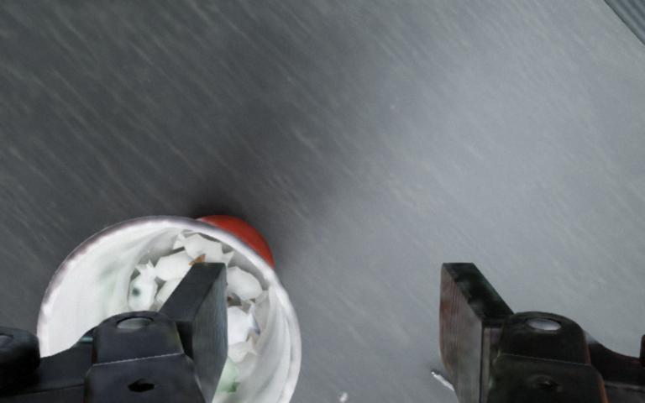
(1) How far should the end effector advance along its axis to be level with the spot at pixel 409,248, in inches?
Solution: 5.8 in.
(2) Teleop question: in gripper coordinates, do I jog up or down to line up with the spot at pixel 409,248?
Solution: Down.
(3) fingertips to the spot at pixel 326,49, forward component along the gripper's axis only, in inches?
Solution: 5.9 in.
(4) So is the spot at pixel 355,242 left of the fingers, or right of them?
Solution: Right.
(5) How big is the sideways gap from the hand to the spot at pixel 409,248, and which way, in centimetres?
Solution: Right by 3.7 cm.
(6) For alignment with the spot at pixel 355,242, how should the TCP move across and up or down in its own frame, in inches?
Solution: Right by 0.5 in; down by 0.9 in.
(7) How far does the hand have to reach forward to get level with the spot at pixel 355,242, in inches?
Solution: 5.8 in.
